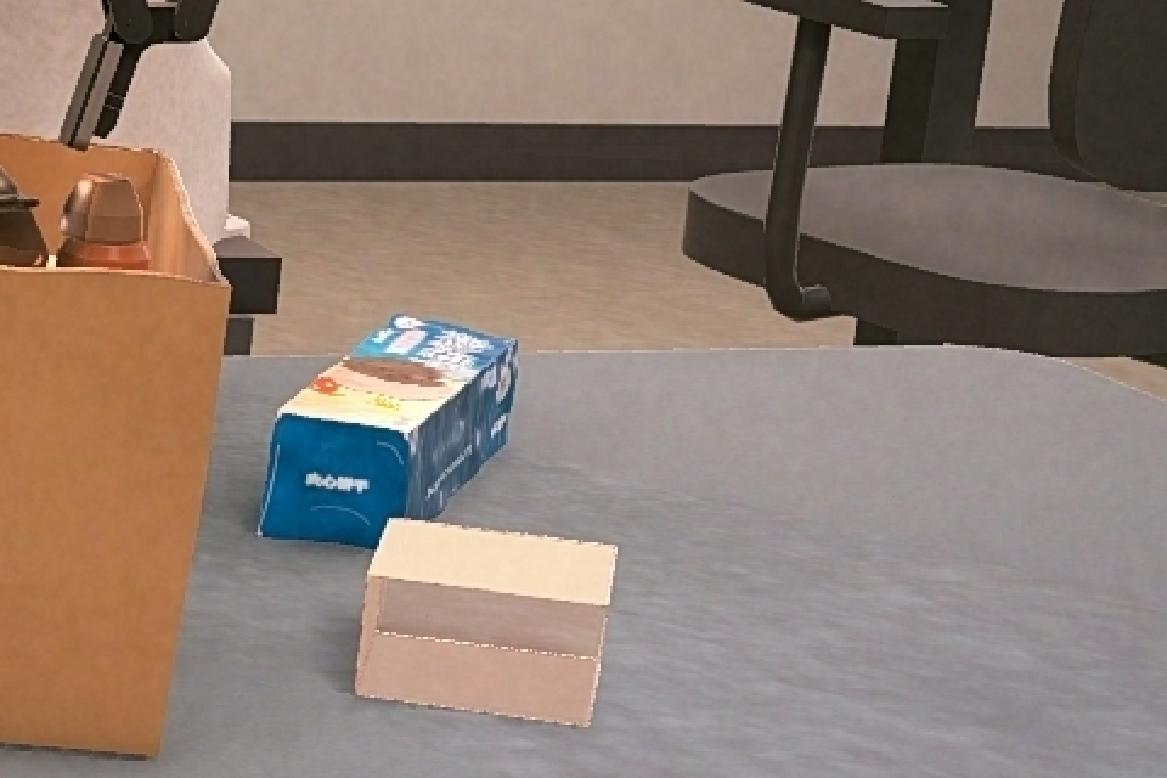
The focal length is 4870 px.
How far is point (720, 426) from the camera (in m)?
2.095
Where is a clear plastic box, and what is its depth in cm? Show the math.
Pixel: (450, 606)
Endpoints: (364, 604), (604, 636)
Apparent size = sqrt((604 - 364)^2 + (636 - 604)^2) = 242 px
Physical size: about 8.1 cm
Depth = focal length * physical size / apparent size = 4870 * 8.1 / 242 = 163.0 cm
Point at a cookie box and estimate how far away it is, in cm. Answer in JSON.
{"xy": [404, 378], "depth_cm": 190.6}
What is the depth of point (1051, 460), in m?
2.103
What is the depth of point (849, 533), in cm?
194.0
